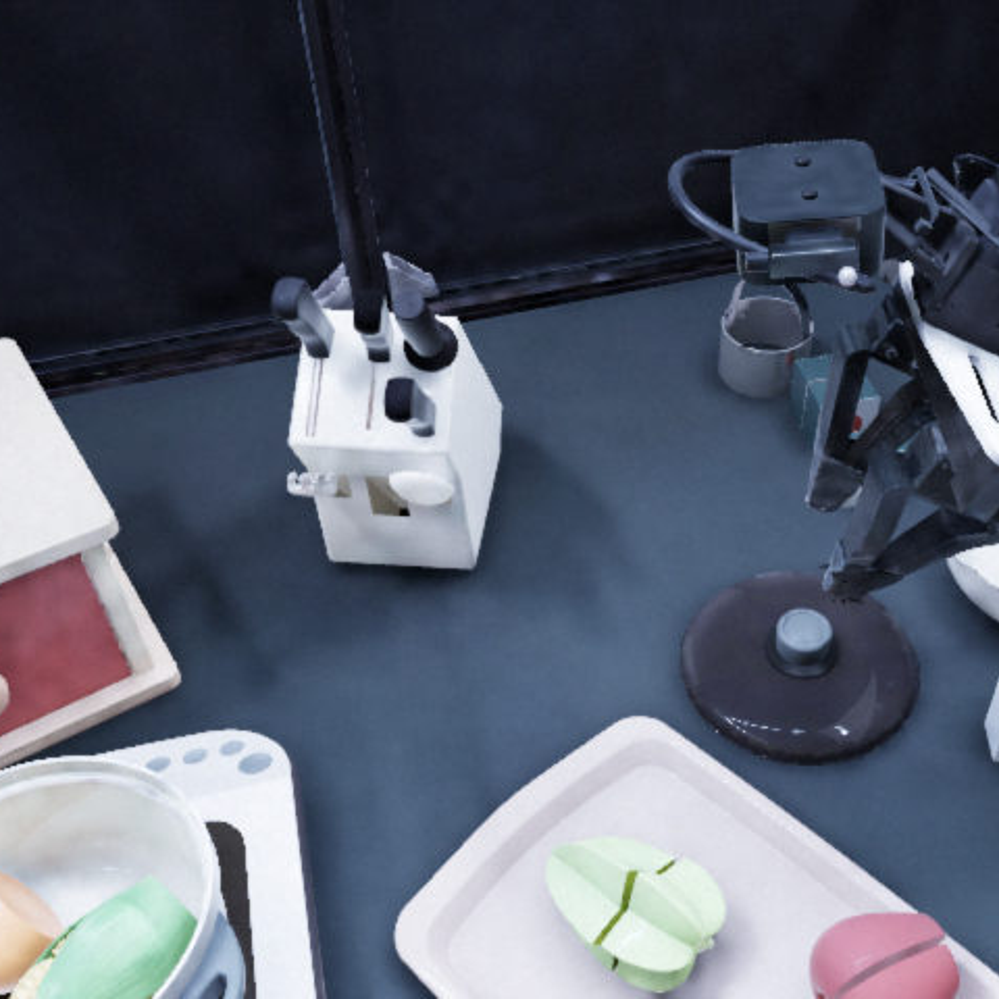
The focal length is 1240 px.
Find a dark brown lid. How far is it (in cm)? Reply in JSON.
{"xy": [775, 692], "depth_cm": 56.6}
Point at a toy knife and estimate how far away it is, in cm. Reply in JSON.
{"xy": [300, 317], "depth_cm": 50.4}
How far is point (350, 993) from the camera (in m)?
0.470
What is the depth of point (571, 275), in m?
0.789
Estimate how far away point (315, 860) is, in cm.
50.9
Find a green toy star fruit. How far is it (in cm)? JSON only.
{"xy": [673, 916], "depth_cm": 45.1}
